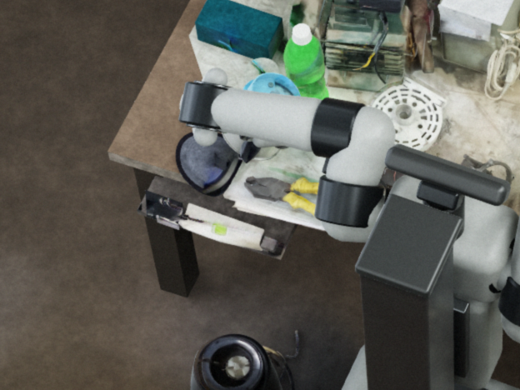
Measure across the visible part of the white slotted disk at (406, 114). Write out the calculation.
Actual span: about 12.4 cm
Opposite edges: (378, 97), (439, 133)
Span in pixels = sqrt((439 - 378)^2 + (133 - 97)^2) = 71 px
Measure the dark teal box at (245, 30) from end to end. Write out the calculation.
Actual span: about 14.9 cm
Opposite edges: (199, 15), (280, 42)
Span in pixels = sqrt((280 - 199)^2 + (42 - 15)^2) = 85 px
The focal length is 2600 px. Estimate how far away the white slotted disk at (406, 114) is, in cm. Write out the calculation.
Depth = focal length * actual span / span in pixels = 2600 * 12.4 / 71 = 454.1 cm
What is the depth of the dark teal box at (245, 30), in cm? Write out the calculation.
Depth = focal length * actual span / span in pixels = 2600 * 14.9 / 85 = 455.8 cm
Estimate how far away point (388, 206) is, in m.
3.57
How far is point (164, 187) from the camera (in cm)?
449.6
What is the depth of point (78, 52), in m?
5.19
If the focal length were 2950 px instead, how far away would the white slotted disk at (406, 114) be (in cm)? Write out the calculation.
Depth = focal length * actual span / span in pixels = 2950 * 12.4 / 71 = 515.2 cm
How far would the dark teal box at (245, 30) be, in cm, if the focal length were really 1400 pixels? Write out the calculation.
Depth = focal length * actual span / span in pixels = 1400 * 14.9 / 85 = 245.4 cm
